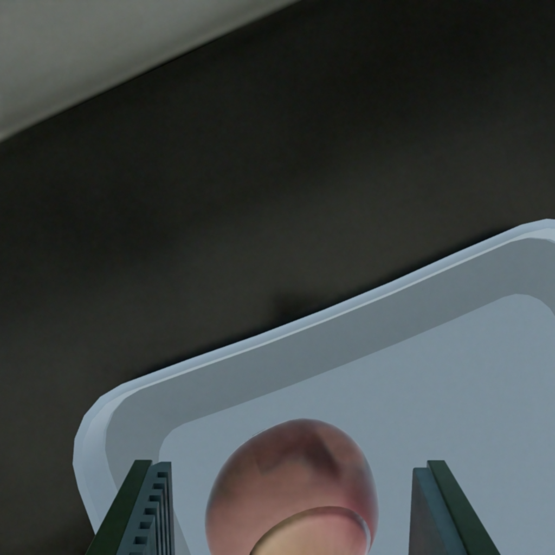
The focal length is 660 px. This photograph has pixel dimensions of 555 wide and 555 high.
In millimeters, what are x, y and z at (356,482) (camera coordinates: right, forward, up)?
(15, 128, -40)

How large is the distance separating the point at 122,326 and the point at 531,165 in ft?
0.345

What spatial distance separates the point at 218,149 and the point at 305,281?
1.49 inches

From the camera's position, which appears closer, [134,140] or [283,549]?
[283,549]

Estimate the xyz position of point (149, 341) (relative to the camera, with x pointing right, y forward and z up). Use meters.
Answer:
(-0.031, 0.160, -0.016)

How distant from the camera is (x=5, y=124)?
0.151m

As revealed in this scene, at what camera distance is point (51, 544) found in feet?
0.531

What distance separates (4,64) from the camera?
12.4 cm

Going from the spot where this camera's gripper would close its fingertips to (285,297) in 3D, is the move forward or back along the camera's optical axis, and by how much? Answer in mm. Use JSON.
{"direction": "forward", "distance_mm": 27}

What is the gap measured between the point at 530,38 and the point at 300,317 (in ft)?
0.280

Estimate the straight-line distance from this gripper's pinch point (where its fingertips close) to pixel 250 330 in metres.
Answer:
0.045

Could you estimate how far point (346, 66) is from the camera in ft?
0.516

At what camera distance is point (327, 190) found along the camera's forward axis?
6.22 inches

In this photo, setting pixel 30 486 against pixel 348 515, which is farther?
pixel 30 486

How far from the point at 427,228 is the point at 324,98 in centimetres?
4.0

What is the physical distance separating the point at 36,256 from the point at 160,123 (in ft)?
0.145

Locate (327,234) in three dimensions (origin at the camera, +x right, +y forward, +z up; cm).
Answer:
(1.2, 15.8, 1.0)

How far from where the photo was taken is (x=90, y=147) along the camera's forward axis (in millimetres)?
160

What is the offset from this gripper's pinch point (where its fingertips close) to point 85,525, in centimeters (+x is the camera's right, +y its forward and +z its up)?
(-4.9, 3.0, -1.3)

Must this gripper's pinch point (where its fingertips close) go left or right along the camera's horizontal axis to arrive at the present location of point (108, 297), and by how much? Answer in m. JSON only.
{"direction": "left", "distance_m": 0.043}

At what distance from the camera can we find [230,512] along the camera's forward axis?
0.125 metres

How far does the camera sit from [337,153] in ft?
0.518

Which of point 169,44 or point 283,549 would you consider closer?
point 283,549

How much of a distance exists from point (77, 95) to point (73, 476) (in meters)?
0.091

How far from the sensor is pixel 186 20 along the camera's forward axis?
5.51 inches
